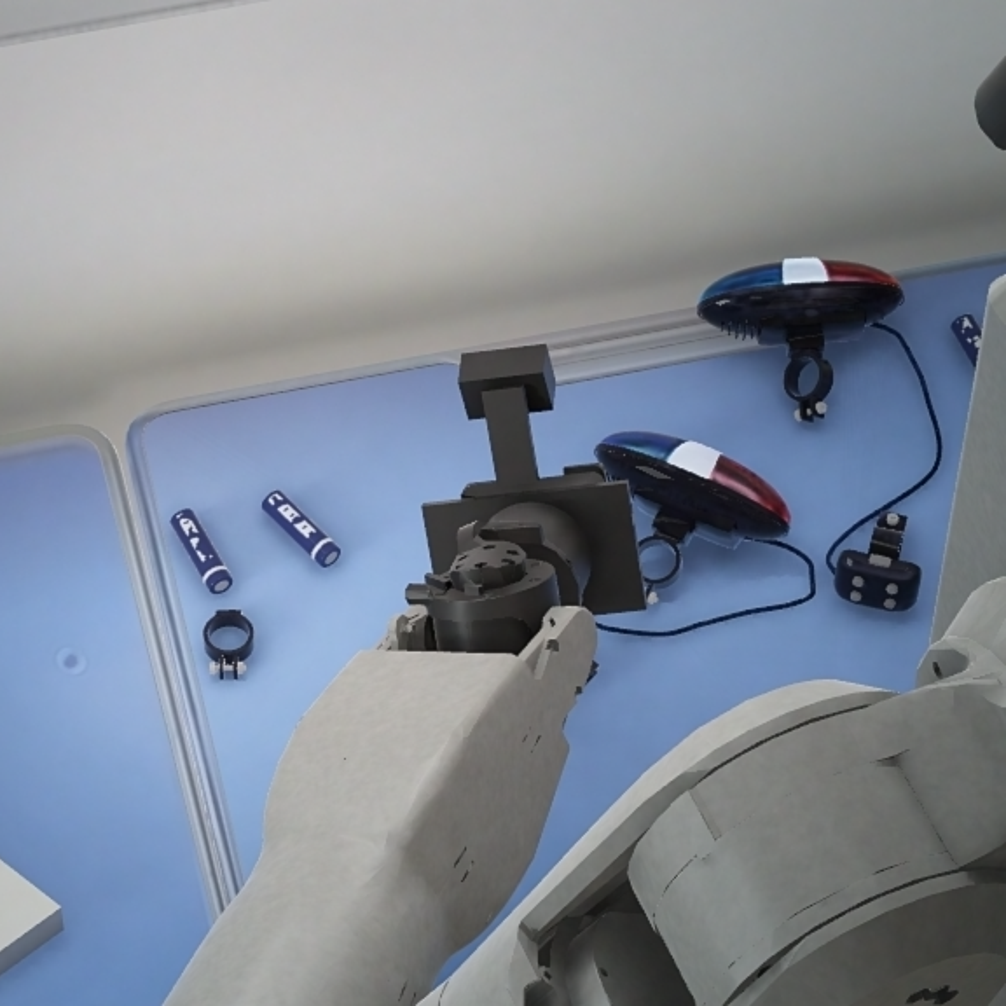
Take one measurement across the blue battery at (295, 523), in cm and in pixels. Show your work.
Real size ≈ 5.1 cm
Edge pixels: (267, 496), (335, 561)
Apparent size = sqrt((335 - 267)^2 + (561 - 496)^2) = 94 px
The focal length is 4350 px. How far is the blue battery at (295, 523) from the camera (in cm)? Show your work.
Depth = focal length * real size / apparent size = 4350 * 5.1 / 94 = 236.0 cm
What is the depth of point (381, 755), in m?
1.906
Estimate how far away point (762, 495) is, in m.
2.226
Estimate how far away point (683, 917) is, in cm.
149.2
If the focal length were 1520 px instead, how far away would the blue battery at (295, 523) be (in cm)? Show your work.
Depth = focal length * real size / apparent size = 1520 * 5.1 / 94 = 82.5 cm
